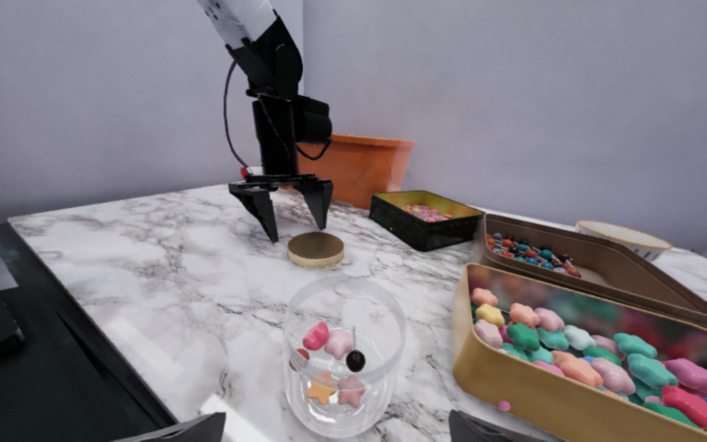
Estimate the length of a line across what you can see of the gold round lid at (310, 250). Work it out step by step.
True size ~ 7.8 cm
Opposite edges: (287, 250), (343, 250)
Size in the image = 343 - 287 = 56 px
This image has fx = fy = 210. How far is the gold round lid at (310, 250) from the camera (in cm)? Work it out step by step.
Distance = focal length * true size / size in the image = 210 * 7.8 / 56 = 29.2 cm
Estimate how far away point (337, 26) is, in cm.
70.5
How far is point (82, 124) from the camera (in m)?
0.385
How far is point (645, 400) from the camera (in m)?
0.156
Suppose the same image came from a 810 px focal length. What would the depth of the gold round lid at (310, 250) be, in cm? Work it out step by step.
Distance = focal length * true size / size in the image = 810 * 7.8 / 56 = 112.8 cm
